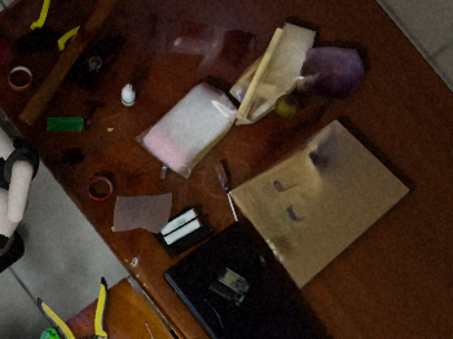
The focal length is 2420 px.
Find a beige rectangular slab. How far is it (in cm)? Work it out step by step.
Position in the image: (333, 212)
Edge pixels: (263, 241), (369, 151)
Span in pixels = sqrt((369 - 263)**2 + (241 - 151)**2) = 139 px
Actual span ~ 24.6 cm
Depth = focal length * actual span / span in pixels = 2420 * 24.6 / 139 = 428.3 cm
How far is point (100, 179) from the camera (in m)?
4.220
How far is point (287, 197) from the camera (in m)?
4.201
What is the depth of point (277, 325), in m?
4.132
